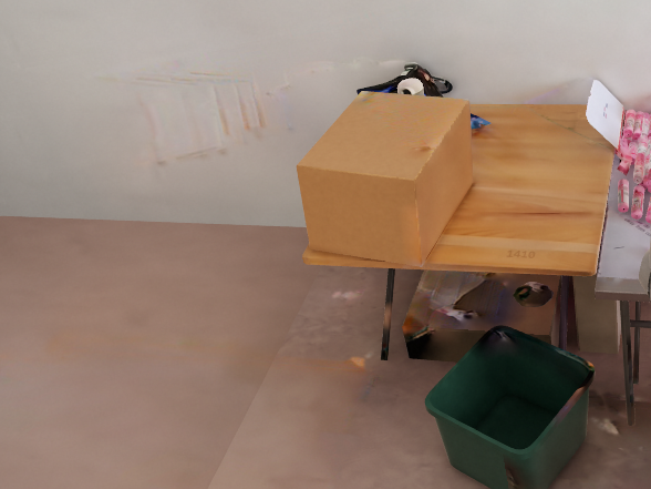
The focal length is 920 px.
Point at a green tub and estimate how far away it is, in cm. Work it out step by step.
Pixel: (534, 433)
Opposite edges: (471, 477), (547, 343)
Span in the image = sqrt((547 - 471)**2 + (477 - 343)**2) = 154 px
Physical span ~ 38.9 cm
Distance = focal length * physical span / span in the image = 920 * 38.9 / 154 = 232.4 cm
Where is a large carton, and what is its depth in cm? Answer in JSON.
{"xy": [395, 215], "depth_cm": 219.6}
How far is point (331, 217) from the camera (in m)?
2.29
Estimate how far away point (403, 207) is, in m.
2.17
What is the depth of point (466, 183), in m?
2.48
